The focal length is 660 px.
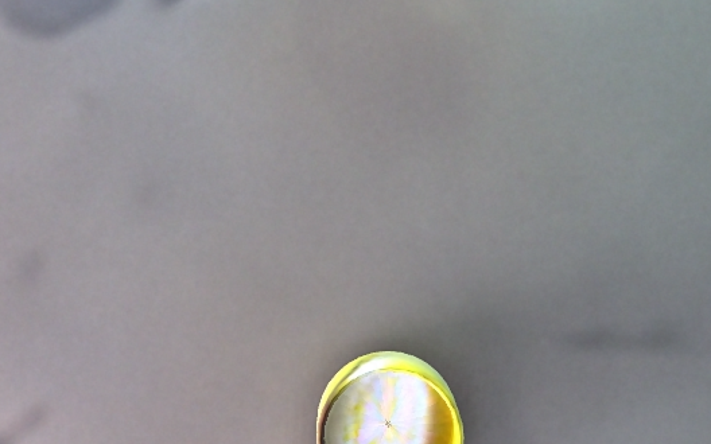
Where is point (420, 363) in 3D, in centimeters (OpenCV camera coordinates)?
(1.8, 3.8, 17.4)

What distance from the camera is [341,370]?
0.179m

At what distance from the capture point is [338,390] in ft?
0.537

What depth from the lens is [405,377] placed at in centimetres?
17.8

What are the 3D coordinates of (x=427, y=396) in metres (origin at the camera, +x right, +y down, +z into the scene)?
(0.020, 0.048, 0.178)

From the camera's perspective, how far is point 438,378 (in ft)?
0.556

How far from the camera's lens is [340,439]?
0.583ft

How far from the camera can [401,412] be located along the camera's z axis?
0.584ft

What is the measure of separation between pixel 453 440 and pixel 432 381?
0.020 m

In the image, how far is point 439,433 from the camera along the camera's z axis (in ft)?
0.582

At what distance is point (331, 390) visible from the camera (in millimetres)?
167

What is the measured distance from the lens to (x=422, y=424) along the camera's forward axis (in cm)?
17.8

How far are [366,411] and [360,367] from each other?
0.018 m

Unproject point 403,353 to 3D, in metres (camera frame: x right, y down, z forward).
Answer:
(0.013, 0.037, 0.180)

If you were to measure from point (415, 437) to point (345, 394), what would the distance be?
22 mm

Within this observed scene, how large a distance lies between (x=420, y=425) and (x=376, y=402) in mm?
14
